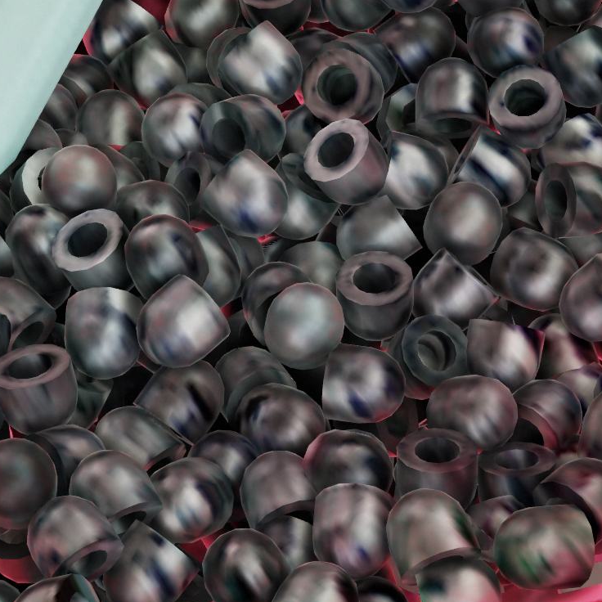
What's the depth of pixel <446, 159> in this frame (inches)? Roughly is fine.
17 in

how far between pixel <513, 24> and pixel <235, 284>
In inches, please. Roughly is fine.
3 in

Distance of pixel <287, 282> from the lens (inches)? Roughly is fine.
16 in

So how far away from us is pixel <184, 390> in this picture (inches)? Roughly is fine.
16 in

Depth of pixel <513, 24> from the viewer (inches)? Roughly is fine.
17 in

dist pixel <442, 236> to pixel <591, 191> (inches)? Roughly is fine.
1 in

Quick one: depth of pixel <591, 191> (inches)? Roughly is fine.
16 in

Along the viewing direction, how far away is pixel <442, 236> (inches)? Roughly is fine.
17 in

